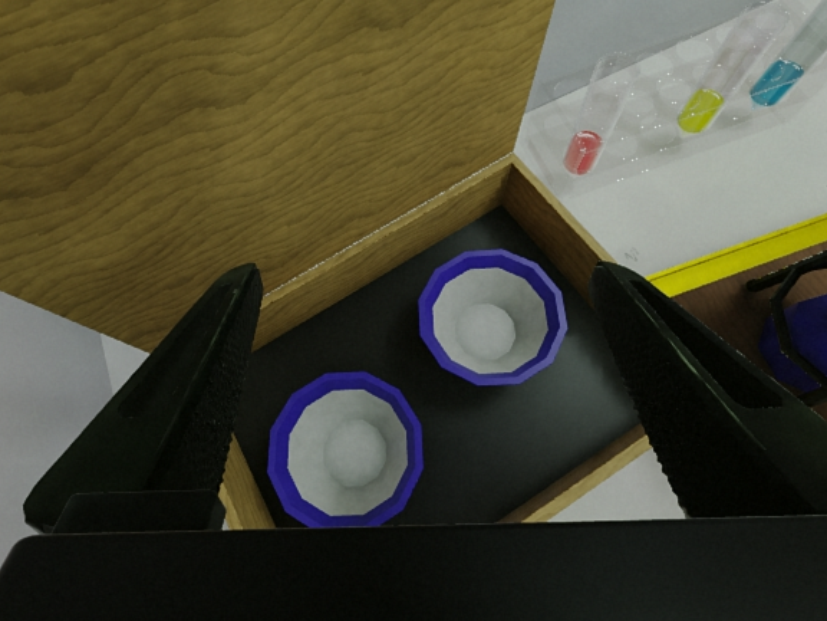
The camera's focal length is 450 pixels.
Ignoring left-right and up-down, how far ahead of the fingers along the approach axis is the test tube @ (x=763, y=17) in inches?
That'd be 11.1 inches.
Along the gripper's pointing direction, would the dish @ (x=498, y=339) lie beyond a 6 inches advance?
No
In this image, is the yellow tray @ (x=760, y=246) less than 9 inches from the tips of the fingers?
No
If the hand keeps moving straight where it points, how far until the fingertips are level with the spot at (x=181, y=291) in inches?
2.9 inches.
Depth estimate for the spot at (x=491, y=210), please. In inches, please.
About 12.8 inches.
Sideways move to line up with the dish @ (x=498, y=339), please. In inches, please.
2.4 inches to the right, approximately.
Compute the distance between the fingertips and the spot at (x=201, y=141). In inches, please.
It measures 3.8 inches.
